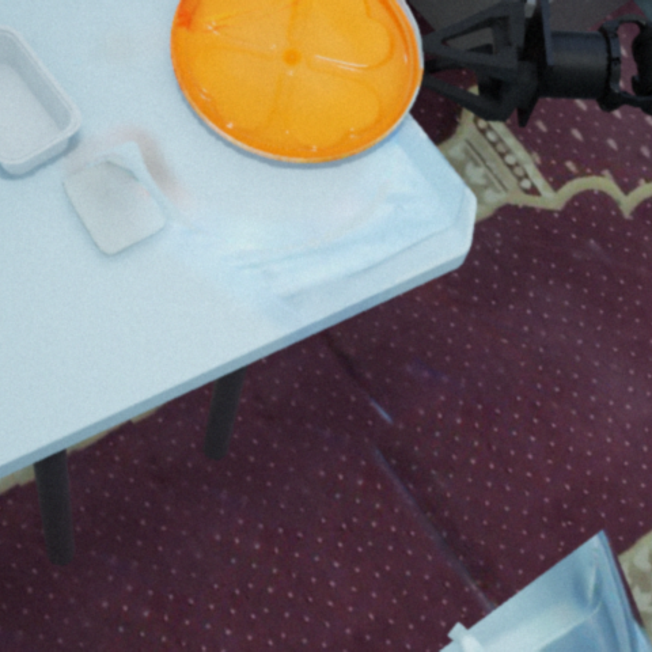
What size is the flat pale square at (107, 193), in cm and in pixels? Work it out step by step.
Real span ≈ 7.4 cm
Edges: (91, 166), (138, 243)
Span in pixels = √((138 - 91)² + (243 - 166)²) = 90 px
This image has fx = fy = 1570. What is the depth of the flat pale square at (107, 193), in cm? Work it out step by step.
Depth = focal length × real span / span in pixels = 1570 × 7.4 / 90 = 129.1 cm
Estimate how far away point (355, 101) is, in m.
1.28
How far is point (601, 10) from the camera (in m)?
2.13
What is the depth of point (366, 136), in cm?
126.3
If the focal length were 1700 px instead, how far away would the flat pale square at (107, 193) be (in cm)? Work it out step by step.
Depth = focal length × real span / span in pixels = 1700 × 7.4 / 90 = 139.8 cm
